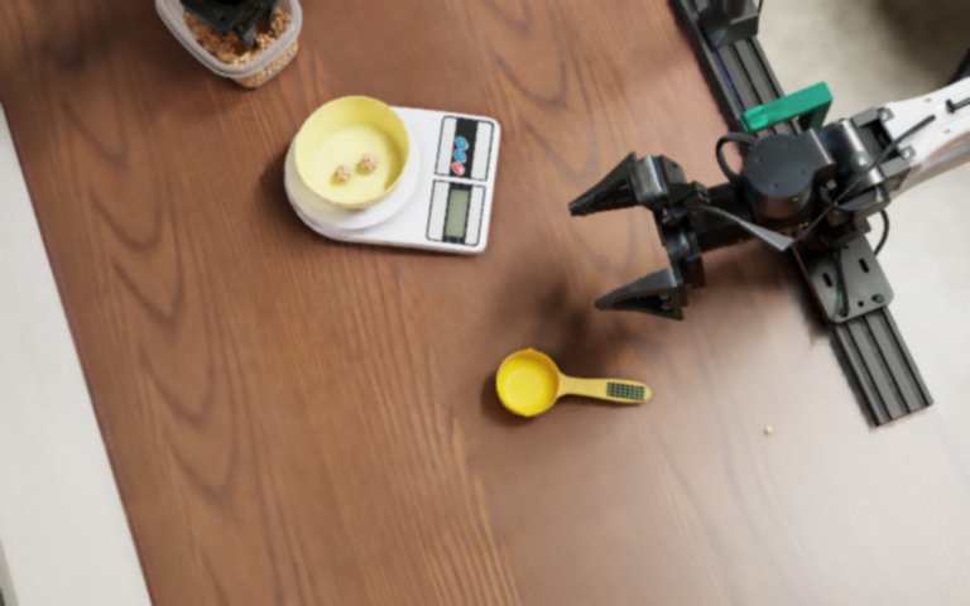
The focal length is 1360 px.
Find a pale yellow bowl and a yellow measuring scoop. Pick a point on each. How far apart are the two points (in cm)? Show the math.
Pale yellow bowl: pixel (365, 121), depth ≈ 144.2 cm
Yellow measuring scoop: pixel (526, 374), depth ≈ 139.8 cm
Gap across the image ≈ 31.4 cm
Depth gap = 144.2 - 139.8 = 4.4 cm
Total distance = √(gap across the image² + depth gap²) = √(31.4² + 4.4²) = 31.7 cm
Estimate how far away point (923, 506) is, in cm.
133.6
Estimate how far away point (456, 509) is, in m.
1.369
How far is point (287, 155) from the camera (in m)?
1.450
